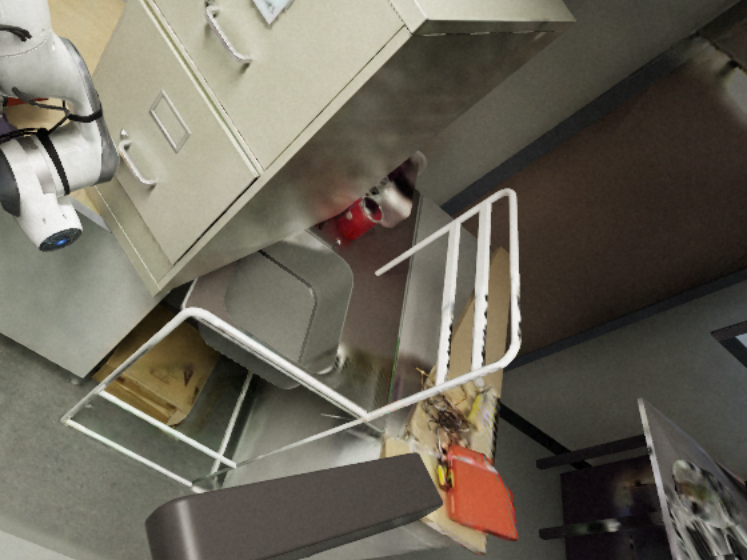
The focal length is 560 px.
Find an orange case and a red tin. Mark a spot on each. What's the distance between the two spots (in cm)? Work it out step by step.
Orange case: pixel (494, 502), depth ≈ 146.6 cm
Red tin: pixel (363, 219), depth ≈ 158.6 cm
Offset in the image plane ≈ 82.5 cm
Depth offset = 158.6 - 146.6 = 12.0 cm
Total distance = sqrt(offset in the image plane^2 + depth offset^2) = sqrt(82.5^2 + 12.0^2) = 83.4 cm
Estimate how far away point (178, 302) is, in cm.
225.3
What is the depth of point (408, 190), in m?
1.750
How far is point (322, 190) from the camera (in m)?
1.177
